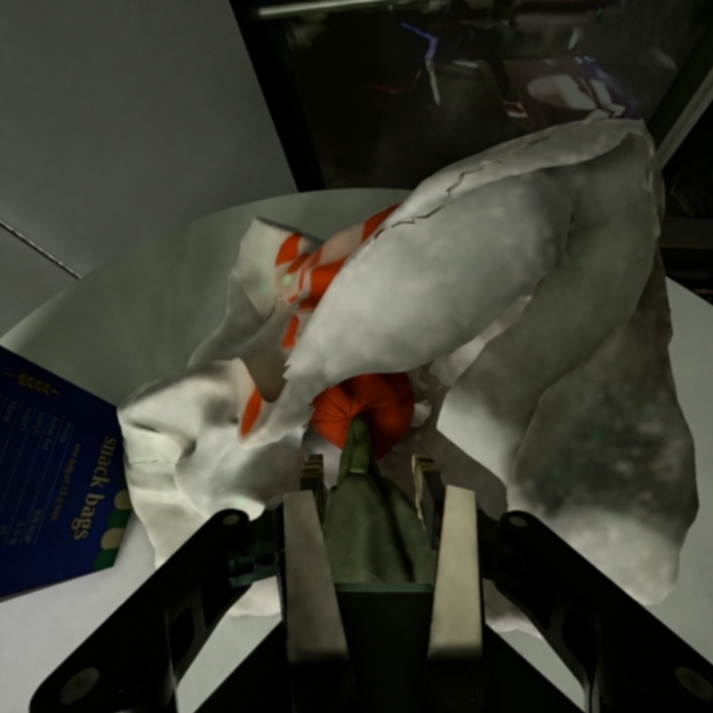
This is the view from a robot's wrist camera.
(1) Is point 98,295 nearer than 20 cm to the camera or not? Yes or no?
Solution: No
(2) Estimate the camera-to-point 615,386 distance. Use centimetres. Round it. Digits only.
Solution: 10
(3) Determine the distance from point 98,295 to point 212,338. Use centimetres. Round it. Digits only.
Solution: 26
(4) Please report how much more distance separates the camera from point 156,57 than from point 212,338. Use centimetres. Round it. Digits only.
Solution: 53
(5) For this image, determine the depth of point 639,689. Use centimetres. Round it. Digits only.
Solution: 6
